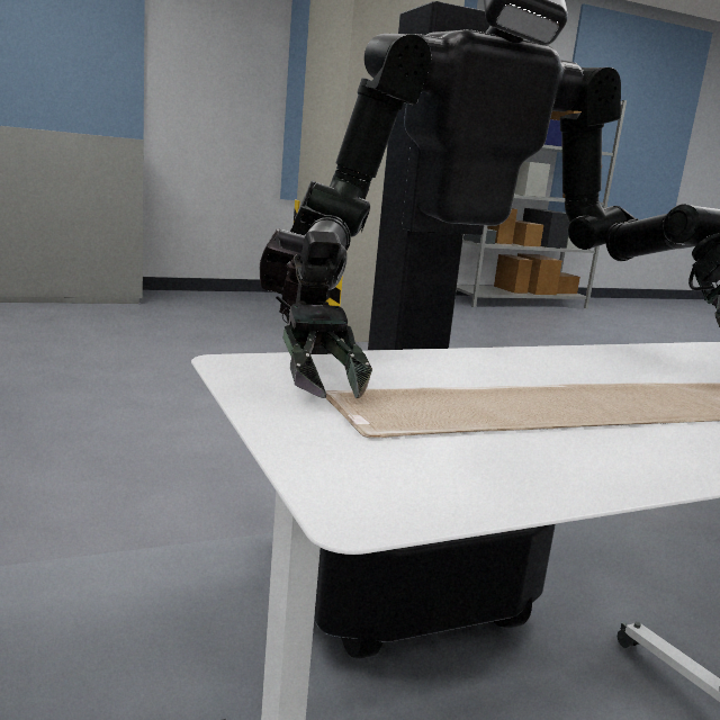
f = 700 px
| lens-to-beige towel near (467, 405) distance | 3 ft |
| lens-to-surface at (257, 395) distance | 3 ft |
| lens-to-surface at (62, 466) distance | 8 ft |
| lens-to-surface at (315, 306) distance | 3 ft |
